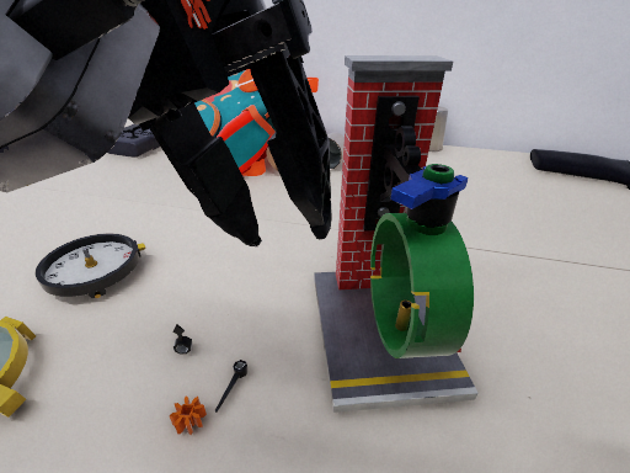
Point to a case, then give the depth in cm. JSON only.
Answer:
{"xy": [449, 285], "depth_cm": 18.7}

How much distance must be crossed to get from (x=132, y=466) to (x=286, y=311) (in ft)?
0.55

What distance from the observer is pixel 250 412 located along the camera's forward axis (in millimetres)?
258

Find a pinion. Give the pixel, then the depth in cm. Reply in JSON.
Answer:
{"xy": [183, 416], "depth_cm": 24.1}

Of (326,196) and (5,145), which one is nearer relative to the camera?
(5,145)

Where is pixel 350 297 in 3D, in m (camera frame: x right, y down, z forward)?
(0.035, 0.062, 0.345)

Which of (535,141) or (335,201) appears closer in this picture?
(335,201)

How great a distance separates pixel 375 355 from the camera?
28.8 cm

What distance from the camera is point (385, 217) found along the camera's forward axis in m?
0.23

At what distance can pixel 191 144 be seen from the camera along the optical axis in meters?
0.15

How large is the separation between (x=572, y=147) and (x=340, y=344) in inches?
28.49

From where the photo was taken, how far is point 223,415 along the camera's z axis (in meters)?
0.26

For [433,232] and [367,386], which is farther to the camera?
[367,386]

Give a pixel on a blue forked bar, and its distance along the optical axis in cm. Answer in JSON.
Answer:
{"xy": [400, 194], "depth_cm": 17.5}

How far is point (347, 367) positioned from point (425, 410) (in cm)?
6.6

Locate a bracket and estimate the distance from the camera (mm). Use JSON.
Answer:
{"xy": [389, 164], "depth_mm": 257}

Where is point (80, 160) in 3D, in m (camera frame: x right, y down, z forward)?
(-0.045, -0.015, 0.066)

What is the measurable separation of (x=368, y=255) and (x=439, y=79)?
6.36 inches

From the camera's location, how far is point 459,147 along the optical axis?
2.487ft

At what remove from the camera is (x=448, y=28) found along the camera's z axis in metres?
0.66

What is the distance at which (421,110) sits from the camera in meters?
0.26

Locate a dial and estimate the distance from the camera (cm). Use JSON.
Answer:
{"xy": [90, 272], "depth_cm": 36.6}
